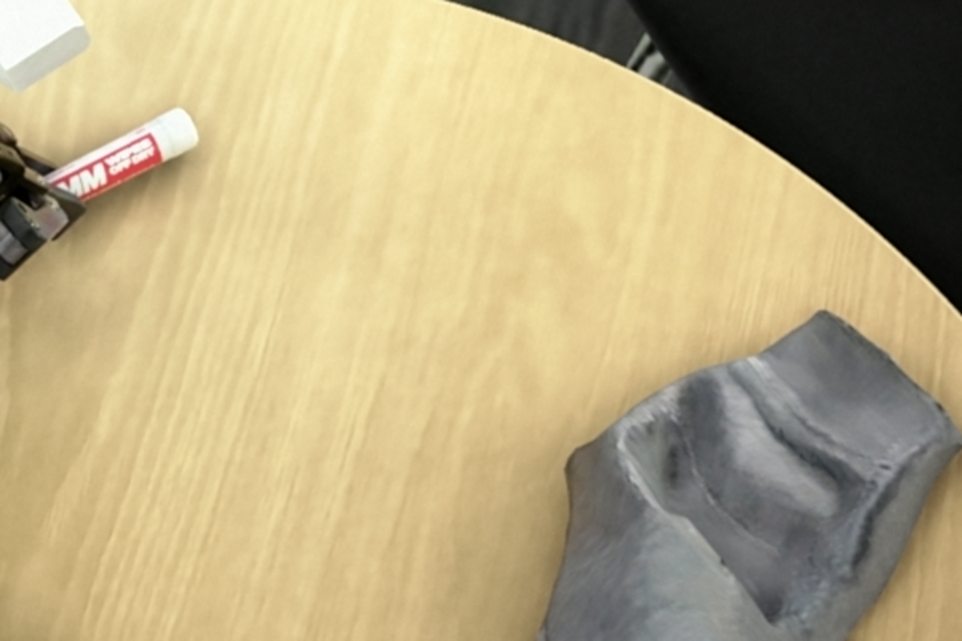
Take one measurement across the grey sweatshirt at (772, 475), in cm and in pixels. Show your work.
Actual size ≈ 15.4 cm
Edge pixels: (566, 475), (939, 475)
Size in the image = 939 - 566 = 373 px
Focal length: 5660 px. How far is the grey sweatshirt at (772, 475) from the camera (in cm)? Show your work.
Distance from the camera = focal length * actual size / size in the image = 5660 * 15.4 / 373 = 233.7 cm
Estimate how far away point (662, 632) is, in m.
2.249
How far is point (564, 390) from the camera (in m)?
2.373
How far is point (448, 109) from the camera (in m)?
2.460
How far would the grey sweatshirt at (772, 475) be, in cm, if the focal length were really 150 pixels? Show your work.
Distance from the camera = focal length * actual size / size in the image = 150 * 15.4 / 373 = 6.2 cm
